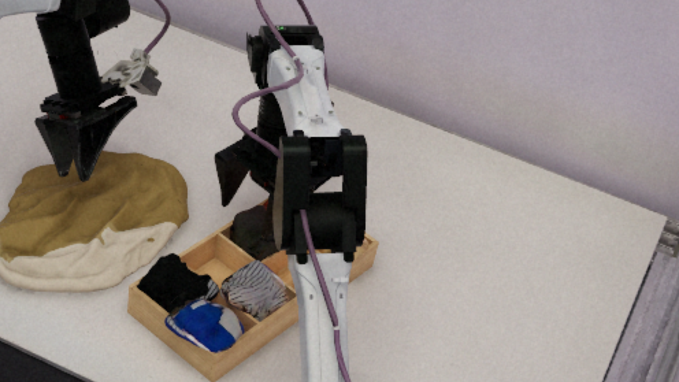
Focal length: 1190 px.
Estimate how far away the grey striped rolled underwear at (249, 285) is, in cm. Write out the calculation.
Physical size ≈ 7.4 cm
Opposite edges: (238, 269), (270, 314)
Size in pixels = √((270 − 238)² + (314 − 269)²) = 55 px
Depth = focal length × physical size / size in pixels = 1190 × 7.4 / 55 = 160.1 cm
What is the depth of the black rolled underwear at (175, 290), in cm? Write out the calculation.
Physical size ≈ 6.1 cm
Opposite edges: (162, 307), (192, 271)
Size in pixels = √((192 − 162)² + (307 − 271)²) = 47 px
Depth = focal length × physical size / size in pixels = 1190 × 6.1 / 47 = 154.4 cm
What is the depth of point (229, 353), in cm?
148.4
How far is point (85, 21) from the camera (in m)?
1.51
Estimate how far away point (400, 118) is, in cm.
190.2
